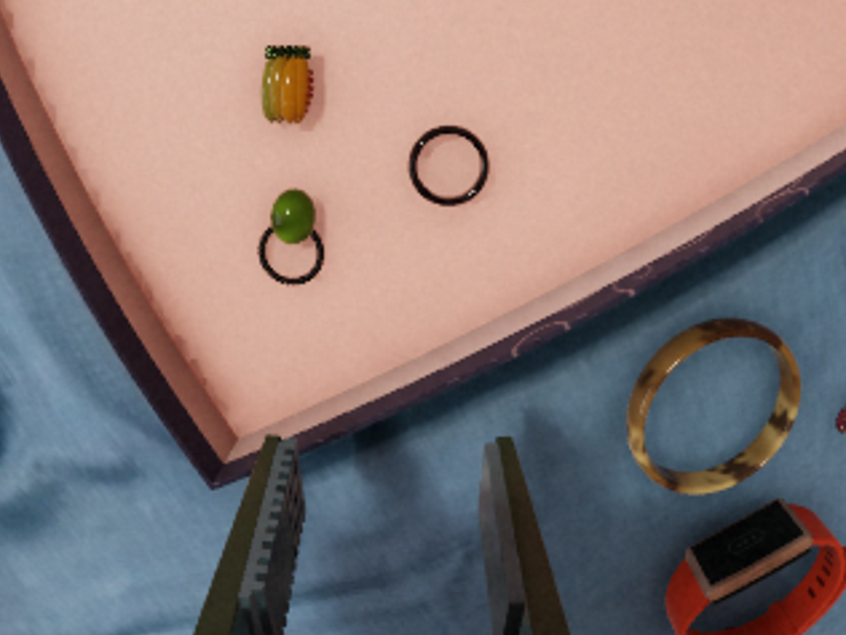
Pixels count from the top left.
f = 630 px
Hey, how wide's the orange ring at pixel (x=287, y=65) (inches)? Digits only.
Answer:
0.6
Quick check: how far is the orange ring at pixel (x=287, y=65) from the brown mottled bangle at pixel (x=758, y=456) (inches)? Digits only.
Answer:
7.6
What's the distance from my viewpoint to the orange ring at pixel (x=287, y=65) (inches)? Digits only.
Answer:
6.2
